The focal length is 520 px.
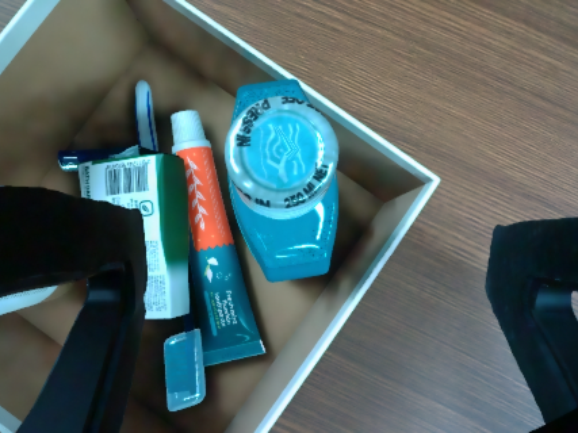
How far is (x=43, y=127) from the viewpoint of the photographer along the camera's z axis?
284 millimetres

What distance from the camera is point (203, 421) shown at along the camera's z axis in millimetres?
305

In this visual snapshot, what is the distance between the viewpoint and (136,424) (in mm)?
279

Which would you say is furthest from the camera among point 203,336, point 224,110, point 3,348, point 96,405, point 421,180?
point 224,110

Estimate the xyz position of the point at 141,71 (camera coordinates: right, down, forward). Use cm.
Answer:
(-9.0, -8.9, 32.1)

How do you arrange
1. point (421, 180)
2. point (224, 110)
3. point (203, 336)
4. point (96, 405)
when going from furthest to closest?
point (224, 110) → point (203, 336) → point (421, 180) → point (96, 405)

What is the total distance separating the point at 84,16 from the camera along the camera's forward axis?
255mm

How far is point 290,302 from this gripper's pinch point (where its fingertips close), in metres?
0.220

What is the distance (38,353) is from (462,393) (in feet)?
0.785

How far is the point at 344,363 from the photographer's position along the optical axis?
310mm

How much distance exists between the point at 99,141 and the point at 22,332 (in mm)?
117

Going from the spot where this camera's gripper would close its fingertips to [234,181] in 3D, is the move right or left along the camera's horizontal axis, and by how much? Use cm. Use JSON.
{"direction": "left", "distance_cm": 2.2}

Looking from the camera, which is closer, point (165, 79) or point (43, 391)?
point (43, 391)

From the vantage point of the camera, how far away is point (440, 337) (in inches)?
12.26

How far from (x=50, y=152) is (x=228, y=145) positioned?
203 millimetres

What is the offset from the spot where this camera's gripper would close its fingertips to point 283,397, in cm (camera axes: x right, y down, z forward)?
(-0.9, 6.7, 11.6)

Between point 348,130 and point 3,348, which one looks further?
point 3,348

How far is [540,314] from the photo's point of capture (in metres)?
0.082

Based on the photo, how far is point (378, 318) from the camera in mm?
312

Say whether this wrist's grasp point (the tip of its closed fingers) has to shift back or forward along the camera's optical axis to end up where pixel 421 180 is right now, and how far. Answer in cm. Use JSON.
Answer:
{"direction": "forward", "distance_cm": 13.2}

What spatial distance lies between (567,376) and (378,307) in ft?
0.792

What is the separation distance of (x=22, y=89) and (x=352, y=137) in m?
0.158

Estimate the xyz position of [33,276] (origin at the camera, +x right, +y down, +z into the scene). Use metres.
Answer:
(-0.024, 0.006, 0.050)

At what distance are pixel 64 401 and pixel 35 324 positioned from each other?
272 millimetres

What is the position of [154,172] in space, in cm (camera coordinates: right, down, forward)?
(-6.9, -2.3, 27.1)

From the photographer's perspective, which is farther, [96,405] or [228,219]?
[228,219]

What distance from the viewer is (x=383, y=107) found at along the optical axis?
0.322m
